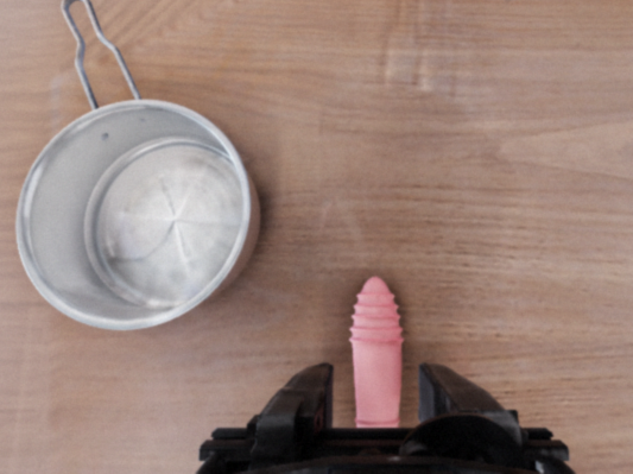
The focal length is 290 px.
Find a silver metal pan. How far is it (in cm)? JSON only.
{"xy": [125, 217], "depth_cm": 15.1}
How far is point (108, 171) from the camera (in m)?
0.152
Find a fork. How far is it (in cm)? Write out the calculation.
Location: (379, 392)
Edges: (352, 352), (401, 352)
Span in the image = 401 - 352 = 49 px
Physical span ~ 2.2 cm
Depth = focal length * physical span / span in the image = 290 * 2.2 / 49 = 13.0 cm
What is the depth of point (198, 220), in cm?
15.0
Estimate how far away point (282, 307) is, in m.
0.146
